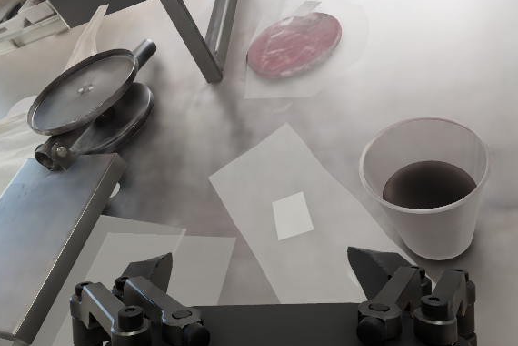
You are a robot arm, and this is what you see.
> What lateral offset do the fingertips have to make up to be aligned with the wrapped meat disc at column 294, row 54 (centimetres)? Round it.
6 centimetres to the right
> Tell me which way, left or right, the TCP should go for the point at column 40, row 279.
left
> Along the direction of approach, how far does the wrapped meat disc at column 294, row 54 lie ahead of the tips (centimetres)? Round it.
30 centimetres
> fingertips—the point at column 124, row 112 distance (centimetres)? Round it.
40 centimetres
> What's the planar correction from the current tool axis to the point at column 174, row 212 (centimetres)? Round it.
7 centimetres to the left; 3 centimetres down
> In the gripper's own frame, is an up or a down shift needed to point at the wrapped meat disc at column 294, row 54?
up
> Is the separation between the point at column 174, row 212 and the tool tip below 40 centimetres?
yep
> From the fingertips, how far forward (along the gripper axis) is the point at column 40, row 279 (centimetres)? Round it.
18 centimetres
